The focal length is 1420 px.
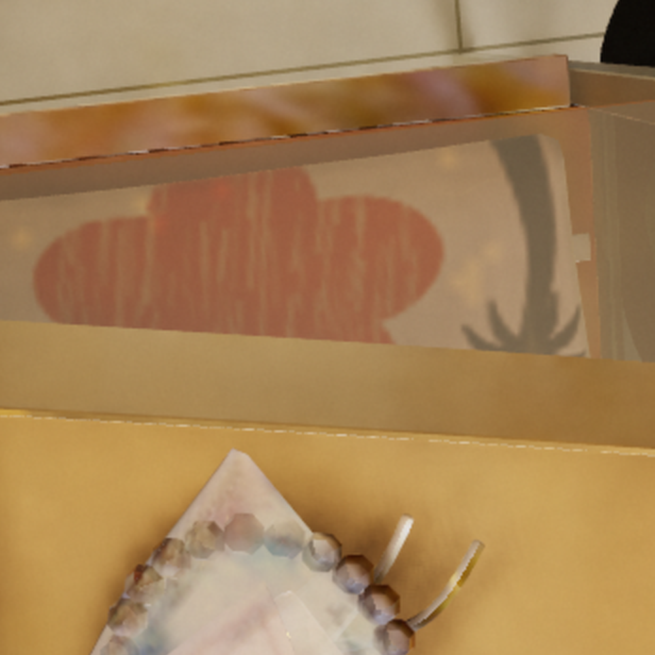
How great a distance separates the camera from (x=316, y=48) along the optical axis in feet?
3.631

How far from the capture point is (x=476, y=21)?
1.105 meters

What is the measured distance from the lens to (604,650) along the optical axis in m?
0.328

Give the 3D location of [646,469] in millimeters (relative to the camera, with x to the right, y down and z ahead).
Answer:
(72, 32, 320)

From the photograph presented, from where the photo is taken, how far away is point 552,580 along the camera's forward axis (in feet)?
1.066

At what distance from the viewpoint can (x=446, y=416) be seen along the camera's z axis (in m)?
0.250

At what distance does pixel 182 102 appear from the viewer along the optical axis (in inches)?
24.03

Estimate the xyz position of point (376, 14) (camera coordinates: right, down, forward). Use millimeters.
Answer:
(37, -235, 1103)

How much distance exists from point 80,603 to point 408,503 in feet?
0.261

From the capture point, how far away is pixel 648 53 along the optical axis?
0.707 metres

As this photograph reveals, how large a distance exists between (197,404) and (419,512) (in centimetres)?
9.2

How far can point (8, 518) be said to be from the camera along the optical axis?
1.050ft

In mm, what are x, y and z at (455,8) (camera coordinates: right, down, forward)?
(97, -240, 1103)

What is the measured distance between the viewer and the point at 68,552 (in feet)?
1.056
